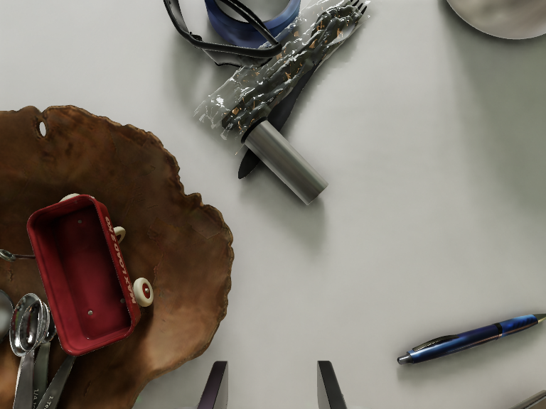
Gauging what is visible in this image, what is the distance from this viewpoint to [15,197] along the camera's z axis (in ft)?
0.771

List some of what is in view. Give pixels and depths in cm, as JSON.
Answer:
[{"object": "toy cart", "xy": [88, 233], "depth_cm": 21.8}, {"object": "blue pen", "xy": [474, 339], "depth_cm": 24.9}, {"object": "silver spoon", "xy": [35, 329], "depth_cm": 23.5}]

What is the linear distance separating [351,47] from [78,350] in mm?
349

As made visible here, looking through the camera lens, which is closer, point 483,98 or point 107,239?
point 107,239

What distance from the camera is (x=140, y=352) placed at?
22.1cm

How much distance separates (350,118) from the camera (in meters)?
0.294

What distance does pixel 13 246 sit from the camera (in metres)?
0.241

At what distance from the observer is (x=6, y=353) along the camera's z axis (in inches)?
9.07

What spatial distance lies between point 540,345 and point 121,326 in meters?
0.348

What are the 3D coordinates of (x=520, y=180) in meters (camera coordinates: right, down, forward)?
(0.239, -0.024, 0.290)

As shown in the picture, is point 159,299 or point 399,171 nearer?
point 159,299

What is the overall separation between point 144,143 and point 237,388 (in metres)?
0.209

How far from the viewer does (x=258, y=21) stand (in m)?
0.273

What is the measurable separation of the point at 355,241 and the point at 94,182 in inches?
8.89

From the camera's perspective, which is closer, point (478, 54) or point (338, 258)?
point (338, 258)

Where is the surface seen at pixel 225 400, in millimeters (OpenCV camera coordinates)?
(-22, 90, 137)

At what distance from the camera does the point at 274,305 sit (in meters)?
0.259

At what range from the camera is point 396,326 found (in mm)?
260
